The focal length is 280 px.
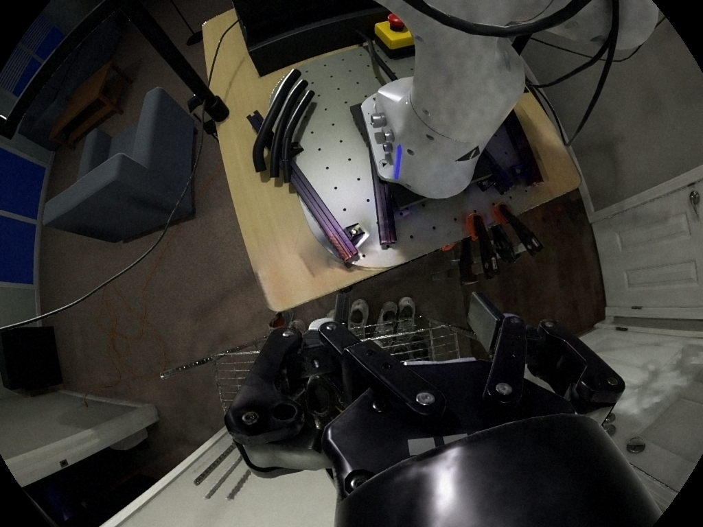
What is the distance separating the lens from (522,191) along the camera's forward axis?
422 millimetres

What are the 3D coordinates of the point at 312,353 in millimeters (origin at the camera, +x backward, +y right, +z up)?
(-111, -17, -38)

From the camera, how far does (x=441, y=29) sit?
0.405ft

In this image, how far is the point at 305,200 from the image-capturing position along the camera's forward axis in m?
0.413

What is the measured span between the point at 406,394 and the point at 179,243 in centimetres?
193.9

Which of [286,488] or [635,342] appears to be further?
[635,342]

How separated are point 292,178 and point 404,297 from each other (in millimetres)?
1149

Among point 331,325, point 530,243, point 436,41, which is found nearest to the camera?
point 331,325

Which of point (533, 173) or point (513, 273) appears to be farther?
point (513, 273)

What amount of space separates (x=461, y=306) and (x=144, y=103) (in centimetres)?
225.7

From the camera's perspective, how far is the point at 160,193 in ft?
3.968

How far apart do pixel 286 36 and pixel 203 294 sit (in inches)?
60.80

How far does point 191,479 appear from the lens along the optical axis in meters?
0.664

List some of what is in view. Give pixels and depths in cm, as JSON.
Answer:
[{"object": "aluminium rail", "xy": [520, 143], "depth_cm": 40.7}, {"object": "black clamp", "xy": [526, 242], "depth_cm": 39.2}, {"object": "wire shelf rack", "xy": [235, 349], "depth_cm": 110.2}]

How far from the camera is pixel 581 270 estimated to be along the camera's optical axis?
4.639 feet

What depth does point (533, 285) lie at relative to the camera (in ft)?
4.702

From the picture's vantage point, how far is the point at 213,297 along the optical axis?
5.079ft

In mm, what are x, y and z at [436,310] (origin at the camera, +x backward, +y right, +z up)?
(-1454, 471, -259)
